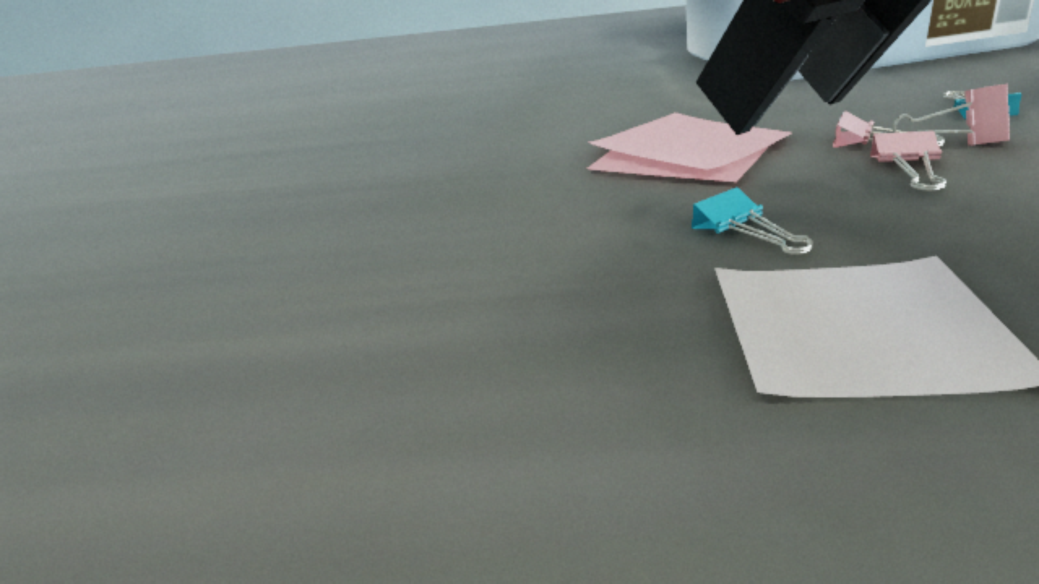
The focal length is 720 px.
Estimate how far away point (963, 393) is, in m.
0.181
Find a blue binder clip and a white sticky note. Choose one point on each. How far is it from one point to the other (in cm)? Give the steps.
Blue binder clip: pixel (728, 210), depth ≈ 28.1 cm
White sticky note: pixel (890, 312), depth ≈ 21.7 cm
Difference in the image plane ≈ 4.9 cm
Depth difference = 28.1 - 21.7 = 6.4 cm
Straight-line distance = √(difference in the image plane² + depth difference²) = √(4.9² + 6.4²) = 8.1 cm
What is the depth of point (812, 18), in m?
0.212
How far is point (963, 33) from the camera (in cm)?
47.9
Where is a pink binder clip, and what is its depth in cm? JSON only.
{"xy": [911, 143], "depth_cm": 32.4}
